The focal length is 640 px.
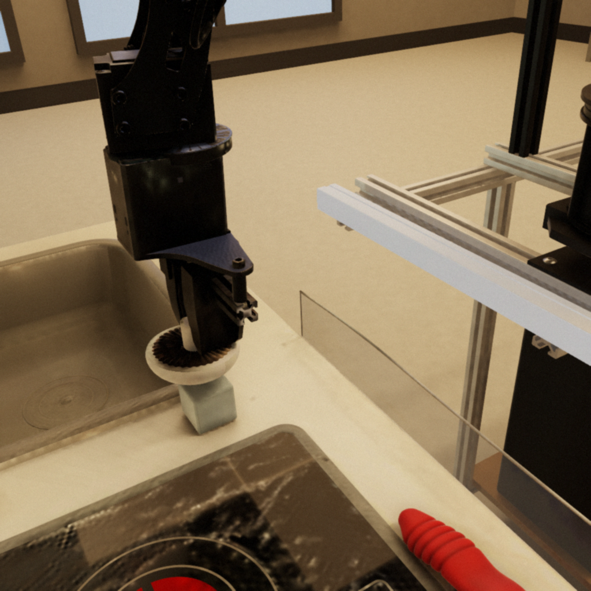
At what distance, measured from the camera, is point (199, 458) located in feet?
1.06

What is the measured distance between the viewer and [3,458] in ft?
1.08

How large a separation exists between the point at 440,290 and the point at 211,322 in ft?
4.07

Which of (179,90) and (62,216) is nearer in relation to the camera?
(179,90)

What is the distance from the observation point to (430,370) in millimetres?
1238

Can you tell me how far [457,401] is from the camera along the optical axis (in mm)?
1157

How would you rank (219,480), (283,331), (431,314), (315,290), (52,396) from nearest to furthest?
1. (219,480)
2. (283,331)
3. (52,396)
4. (431,314)
5. (315,290)

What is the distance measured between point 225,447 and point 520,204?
1.77m

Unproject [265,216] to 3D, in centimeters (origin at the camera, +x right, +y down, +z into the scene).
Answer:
(-9.1, -23.6, 190.6)

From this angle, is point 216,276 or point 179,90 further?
point 216,276

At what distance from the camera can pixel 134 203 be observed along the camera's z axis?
10.45 inches

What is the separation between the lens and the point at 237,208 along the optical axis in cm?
196.7

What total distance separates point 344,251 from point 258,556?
1.44 metres

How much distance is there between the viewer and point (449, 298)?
146.6cm

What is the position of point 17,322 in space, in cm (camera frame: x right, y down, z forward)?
(-23.8, 2.3, 54.4)

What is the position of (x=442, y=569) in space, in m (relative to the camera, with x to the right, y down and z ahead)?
(0.058, 0.108, 0.252)

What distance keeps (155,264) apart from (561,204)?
0.31m

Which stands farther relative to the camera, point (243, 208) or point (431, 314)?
point (243, 208)

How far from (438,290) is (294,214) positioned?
0.58 metres

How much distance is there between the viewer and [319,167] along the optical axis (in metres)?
2.26

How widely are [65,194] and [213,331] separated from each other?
6.499ft

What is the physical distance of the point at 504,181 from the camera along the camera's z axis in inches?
25.65

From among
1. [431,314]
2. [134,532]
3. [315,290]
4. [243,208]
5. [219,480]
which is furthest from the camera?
[243,208]
